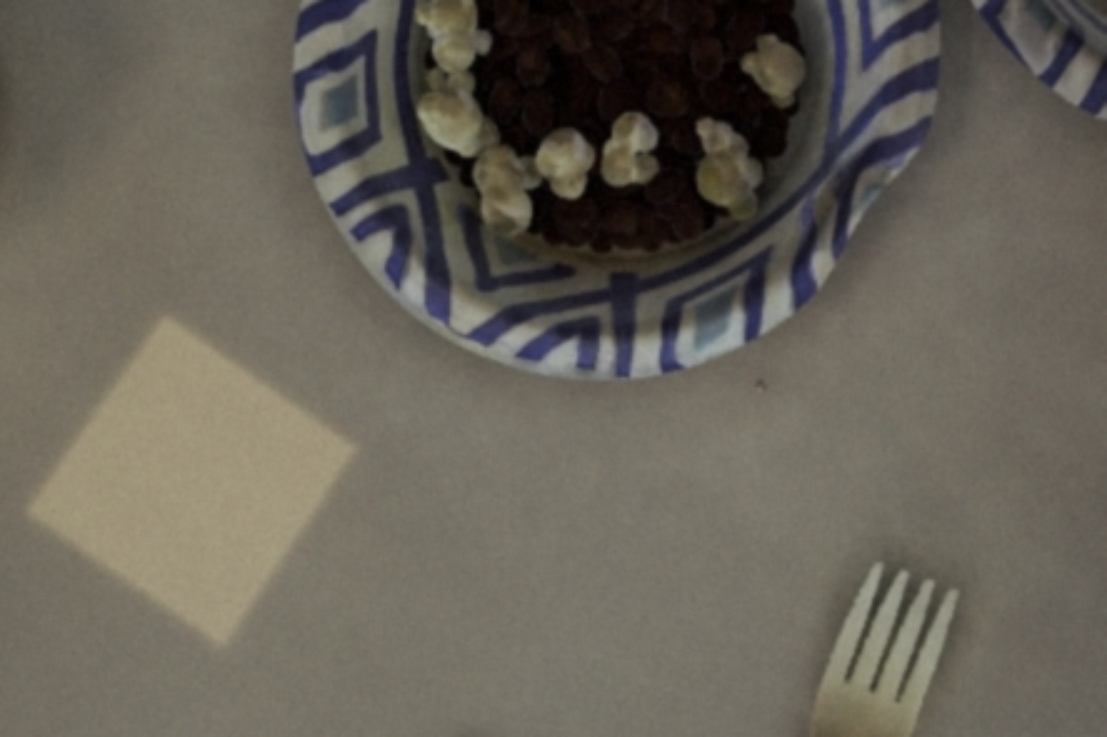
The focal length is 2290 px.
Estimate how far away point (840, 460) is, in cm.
55.6
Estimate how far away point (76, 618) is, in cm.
57.3
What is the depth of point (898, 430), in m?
0.555
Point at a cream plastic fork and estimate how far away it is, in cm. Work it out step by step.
Pixel: (840, 735)
Endpoints: (829, 657), (925, 691)
Size in pixels = √((925 - 829)² + (691 - 657)²) = 102 px
Real size ≈ 2.4 cm
Distance = focal length · real size / size in pixels = 2290 · 2.4 / 102 = 53.9 cm
